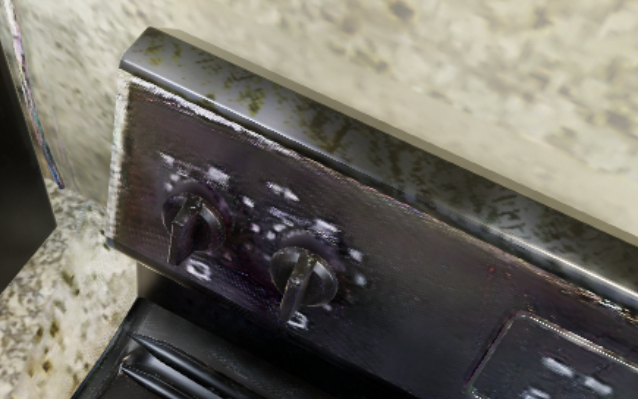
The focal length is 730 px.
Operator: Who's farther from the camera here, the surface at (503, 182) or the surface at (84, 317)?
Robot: the surface at (84, 317)
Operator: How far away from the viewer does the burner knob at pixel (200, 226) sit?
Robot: 440 mm
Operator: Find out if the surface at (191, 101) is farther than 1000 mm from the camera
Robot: no
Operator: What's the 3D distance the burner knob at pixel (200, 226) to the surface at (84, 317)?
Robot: 315 mm
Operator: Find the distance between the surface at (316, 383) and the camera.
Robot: 607 mm
